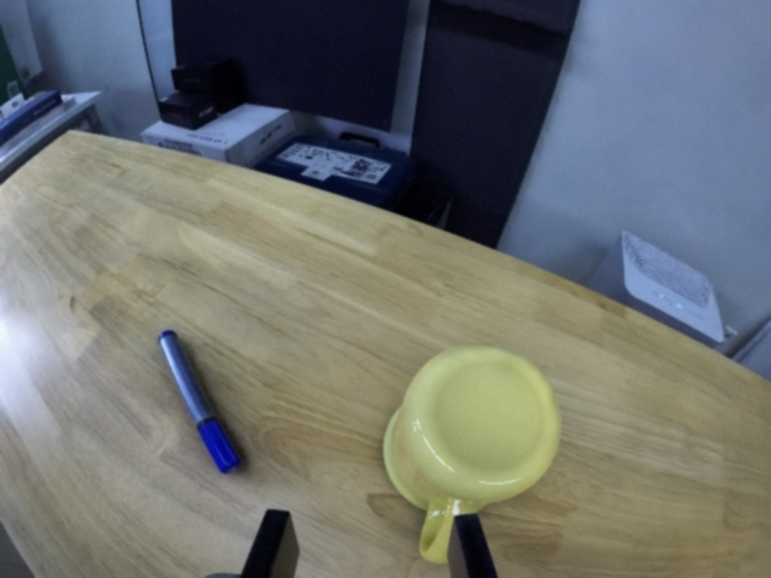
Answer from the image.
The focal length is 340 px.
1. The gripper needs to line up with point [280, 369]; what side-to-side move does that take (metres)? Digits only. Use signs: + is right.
-0.078
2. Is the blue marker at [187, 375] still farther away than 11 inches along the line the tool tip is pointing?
nope
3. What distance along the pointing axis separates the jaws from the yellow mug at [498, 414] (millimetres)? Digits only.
68
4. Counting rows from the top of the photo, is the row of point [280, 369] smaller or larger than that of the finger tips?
smaller
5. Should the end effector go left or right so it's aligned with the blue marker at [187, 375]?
left
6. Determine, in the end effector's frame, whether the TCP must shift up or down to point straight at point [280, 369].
down
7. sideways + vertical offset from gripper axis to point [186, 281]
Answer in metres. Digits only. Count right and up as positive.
-0.191, +0.043
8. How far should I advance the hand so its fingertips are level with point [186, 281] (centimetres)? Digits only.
22.1
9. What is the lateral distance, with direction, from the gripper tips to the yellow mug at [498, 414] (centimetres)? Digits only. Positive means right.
+5.9
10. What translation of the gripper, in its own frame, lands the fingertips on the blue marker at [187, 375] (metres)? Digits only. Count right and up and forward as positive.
-0.145, -0.015, +0.134
